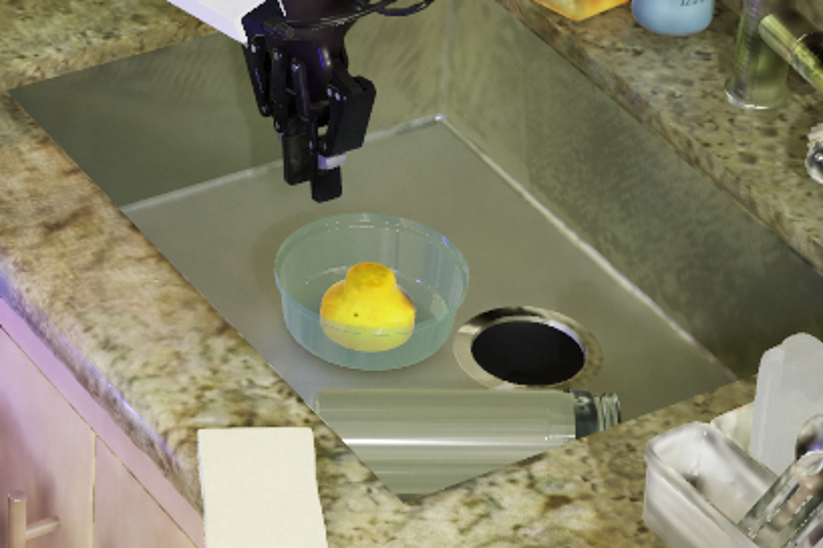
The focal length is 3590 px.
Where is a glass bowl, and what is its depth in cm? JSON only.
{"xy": [417, 244], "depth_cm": 255.3}
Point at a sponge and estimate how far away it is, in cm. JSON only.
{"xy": [270, 532], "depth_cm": 207.0}
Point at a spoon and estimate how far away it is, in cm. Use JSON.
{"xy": [767, 532], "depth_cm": 200.4}
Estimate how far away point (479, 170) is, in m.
2.697
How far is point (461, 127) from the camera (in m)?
2.724
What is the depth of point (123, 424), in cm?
220.6
